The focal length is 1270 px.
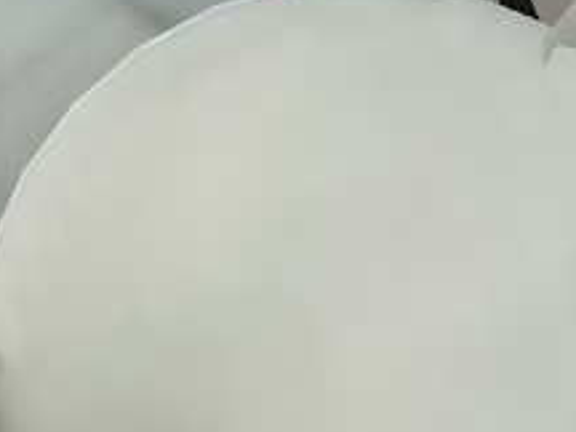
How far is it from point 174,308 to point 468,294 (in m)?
0.014

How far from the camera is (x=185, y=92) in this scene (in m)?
0.064

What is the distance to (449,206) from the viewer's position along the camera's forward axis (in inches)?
2.47

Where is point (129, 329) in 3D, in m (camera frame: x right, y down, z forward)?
(-0.008, 0.006, 0.063)

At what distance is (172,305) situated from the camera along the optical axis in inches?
2.49

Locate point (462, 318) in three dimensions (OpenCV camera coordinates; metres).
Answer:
(0.009, 0.005, 0.062)

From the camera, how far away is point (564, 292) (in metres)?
0.062

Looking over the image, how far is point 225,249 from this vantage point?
0.063m

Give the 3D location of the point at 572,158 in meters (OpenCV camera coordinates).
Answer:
(0.014, -0.003, 0.063)

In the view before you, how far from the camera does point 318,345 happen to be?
0.205 feet

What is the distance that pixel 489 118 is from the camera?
0.063m

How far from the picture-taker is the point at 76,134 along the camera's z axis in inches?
2.58

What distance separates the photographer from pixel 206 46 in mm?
65

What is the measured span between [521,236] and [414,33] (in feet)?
0.038

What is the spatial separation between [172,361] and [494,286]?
1.6 centimetres
